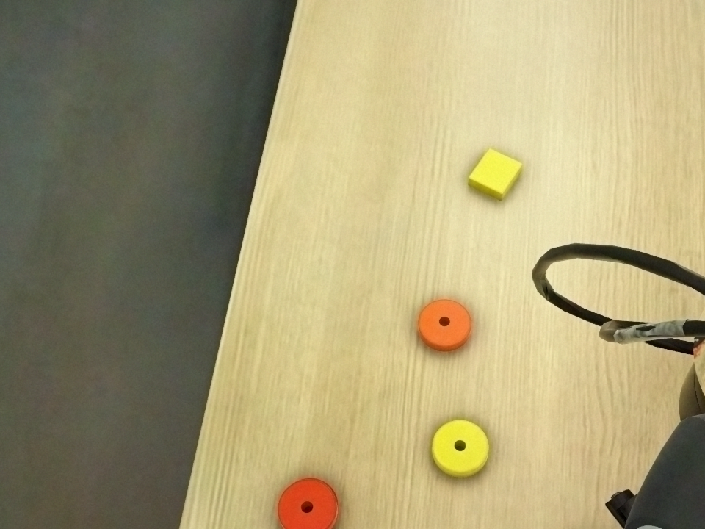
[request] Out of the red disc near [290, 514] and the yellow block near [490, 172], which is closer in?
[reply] the red disc
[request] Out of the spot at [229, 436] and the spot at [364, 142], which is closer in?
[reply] the spot at [229, 436]
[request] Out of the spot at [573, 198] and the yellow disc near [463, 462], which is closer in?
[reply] the yellow disc near [463, 462]
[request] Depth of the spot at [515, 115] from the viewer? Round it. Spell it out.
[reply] eighty-four centimetres
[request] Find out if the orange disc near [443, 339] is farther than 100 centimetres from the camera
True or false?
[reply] false
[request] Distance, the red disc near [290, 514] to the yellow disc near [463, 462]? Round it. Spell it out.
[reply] eleven centimetres
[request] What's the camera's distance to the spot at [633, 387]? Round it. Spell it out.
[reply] seventy-two centimetres
